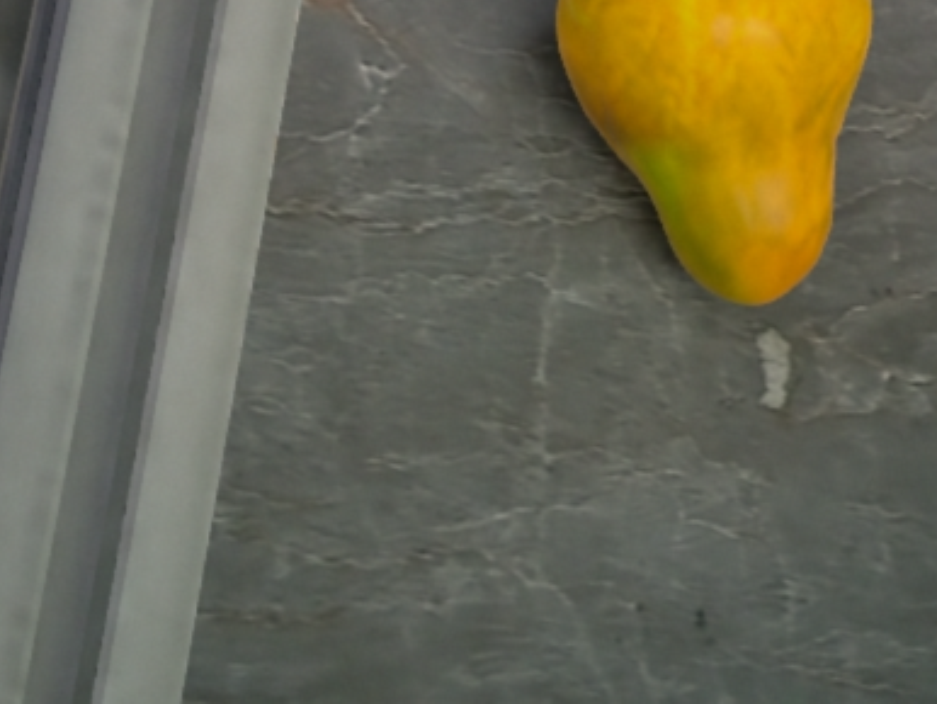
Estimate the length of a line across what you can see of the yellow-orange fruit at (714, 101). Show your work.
True size ≈ 6.1 cm
Edges: (623, 160), (871, 1)
Apparent size = √((871 - 623)² + (160 - 1)²) = 295 px
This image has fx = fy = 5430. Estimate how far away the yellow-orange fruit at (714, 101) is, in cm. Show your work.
Distance = focal length · true size / apparent size = 5430 · 6.1 / 295 = 112.3 cm
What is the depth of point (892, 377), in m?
1.16
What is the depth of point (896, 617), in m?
1.13
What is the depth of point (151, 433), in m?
0.67
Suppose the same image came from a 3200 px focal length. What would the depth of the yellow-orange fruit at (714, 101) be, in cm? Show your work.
Distance = focal length · true size / apparent size = 3200 · 6.1 / 295 = 66.2 cm
